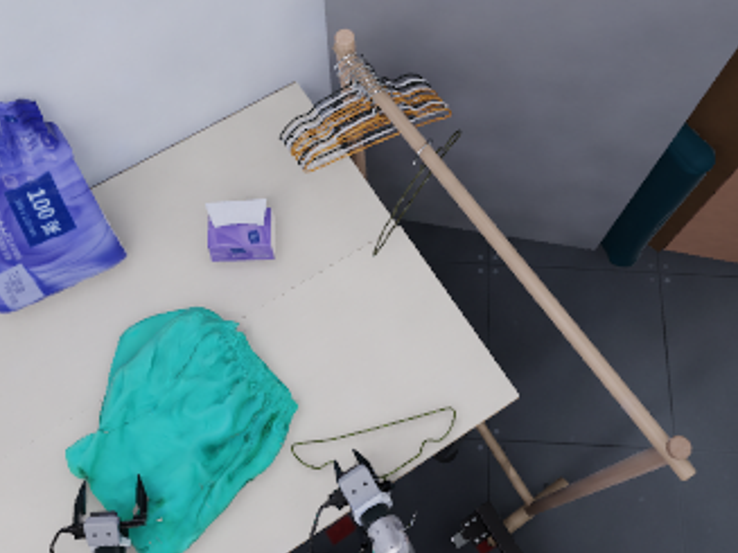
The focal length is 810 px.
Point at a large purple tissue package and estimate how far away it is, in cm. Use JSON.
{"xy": [44, 242], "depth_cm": 142.1}
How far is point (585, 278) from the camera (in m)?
2.386
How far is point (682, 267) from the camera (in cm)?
240.5
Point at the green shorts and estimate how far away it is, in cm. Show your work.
Pixel: (197, 452)
Opposite edges: (90, 490), (261, 358)
Apparent size = √((261 − 90)² + (490 − 358)²) = 216 px
Physical size ≈ 35.8 cm
Distance from the camera = focal length × physical size ÷ apparent size = 810 × 35.8 ÷ 216 = 134.2 cm
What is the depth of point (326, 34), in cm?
166.2
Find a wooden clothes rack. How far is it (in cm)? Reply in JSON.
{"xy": [675, 459], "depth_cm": 111.5}
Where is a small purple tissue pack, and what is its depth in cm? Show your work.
Pixel: (242, 235)
Opposite edges: (207, 232), (274, 228)
Apparent size = √((274 − 207)² + (232 − 228)²) = 67 px
Physical size ≈ 12.5 cm
Distance from the camera = focal length × physical size ÷ apparent size = 810 × 12.5 ÷ 67 = 151.1 cm
